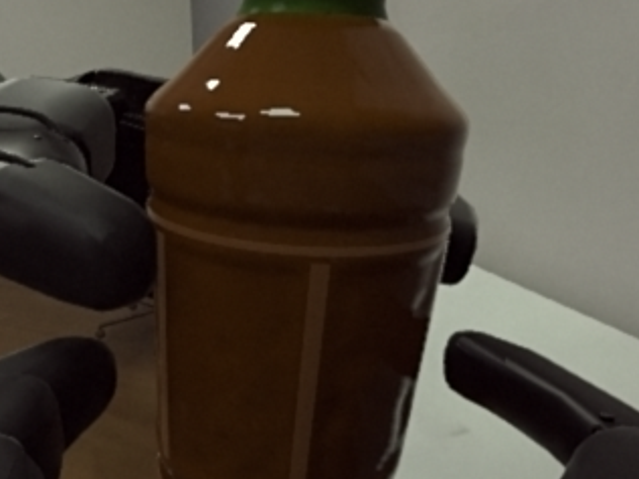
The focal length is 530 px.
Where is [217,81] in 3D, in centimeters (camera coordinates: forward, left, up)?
(8.5, 1.7, 2.4)

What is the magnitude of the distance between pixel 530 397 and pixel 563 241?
0.894 m

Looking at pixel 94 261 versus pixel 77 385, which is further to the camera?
pixel 77 385

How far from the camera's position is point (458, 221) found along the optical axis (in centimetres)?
12.2

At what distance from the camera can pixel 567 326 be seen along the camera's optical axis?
837 mm

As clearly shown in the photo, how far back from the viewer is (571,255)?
3.032 ft

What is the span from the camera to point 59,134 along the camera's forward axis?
119mm

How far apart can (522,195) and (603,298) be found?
0.233 meters

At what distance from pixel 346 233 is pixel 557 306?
0.917 meters

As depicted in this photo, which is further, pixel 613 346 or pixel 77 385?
pixel 613 346

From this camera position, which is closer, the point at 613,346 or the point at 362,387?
the point at 362,387

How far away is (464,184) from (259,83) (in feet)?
3.673

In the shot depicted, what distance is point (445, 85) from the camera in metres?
1.204

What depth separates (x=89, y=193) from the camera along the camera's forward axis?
0.093 metres

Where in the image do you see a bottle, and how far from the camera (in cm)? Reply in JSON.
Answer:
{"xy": [259, 249], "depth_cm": 8.3}

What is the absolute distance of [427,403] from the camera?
0.602 metres

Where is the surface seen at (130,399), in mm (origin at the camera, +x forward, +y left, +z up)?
(1831, 714, -600)

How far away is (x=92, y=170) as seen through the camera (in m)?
0.132
